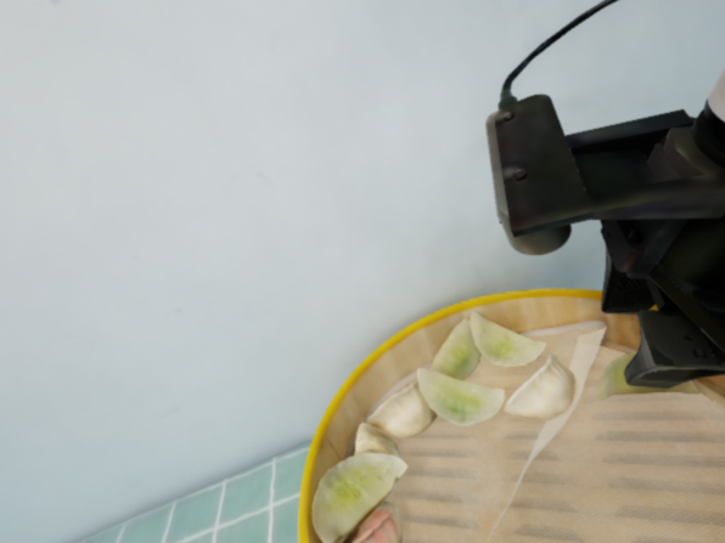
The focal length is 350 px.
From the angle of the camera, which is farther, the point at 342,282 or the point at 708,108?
the point at 342,282

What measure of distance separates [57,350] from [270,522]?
0.202 metres

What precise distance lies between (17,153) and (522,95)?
0.334 meters

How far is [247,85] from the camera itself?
0.224 m

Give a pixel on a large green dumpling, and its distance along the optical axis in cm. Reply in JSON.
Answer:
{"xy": [333, 509], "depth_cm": 19.6}

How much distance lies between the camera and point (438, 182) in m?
0.271

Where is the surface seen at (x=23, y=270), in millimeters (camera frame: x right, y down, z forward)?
(-225, -1, 235)

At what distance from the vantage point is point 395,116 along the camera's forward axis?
24.8 cm

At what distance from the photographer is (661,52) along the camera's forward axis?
271 mm

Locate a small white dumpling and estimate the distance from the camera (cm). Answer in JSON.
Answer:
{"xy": [365, 437], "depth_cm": 23.6}

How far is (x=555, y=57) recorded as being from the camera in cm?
25.6

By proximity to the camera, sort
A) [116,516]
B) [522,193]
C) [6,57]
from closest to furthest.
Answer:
[522,193], [6,57], [116,516]

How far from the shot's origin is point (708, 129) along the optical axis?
118mm

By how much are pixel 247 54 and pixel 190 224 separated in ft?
0.380

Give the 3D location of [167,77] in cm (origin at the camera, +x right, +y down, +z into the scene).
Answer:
(-11.8, -11.8, 21.4)

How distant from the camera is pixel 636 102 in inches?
11.07

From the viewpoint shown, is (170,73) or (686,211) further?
(170,73)

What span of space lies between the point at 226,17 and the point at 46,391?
11.54 inches

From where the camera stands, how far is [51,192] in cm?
22.3
